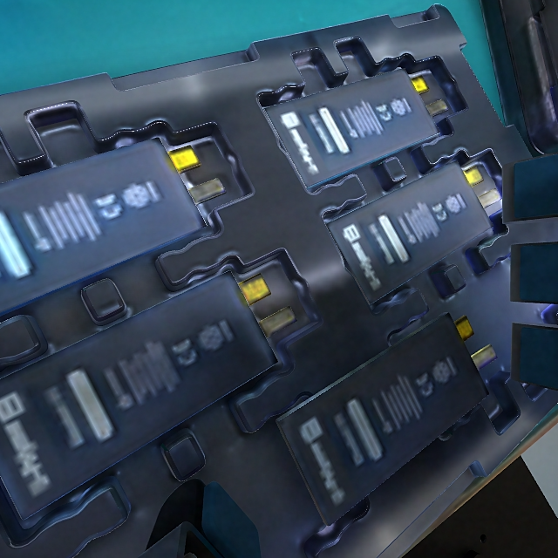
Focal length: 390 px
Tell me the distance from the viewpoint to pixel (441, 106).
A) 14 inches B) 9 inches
B) 9 inches
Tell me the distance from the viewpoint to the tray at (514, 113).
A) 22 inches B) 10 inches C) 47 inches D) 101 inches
B) 10 inches
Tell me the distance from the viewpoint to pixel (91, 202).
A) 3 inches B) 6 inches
B) 6 inches
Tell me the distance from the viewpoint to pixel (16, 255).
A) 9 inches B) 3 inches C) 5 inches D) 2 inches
C) 5 inches
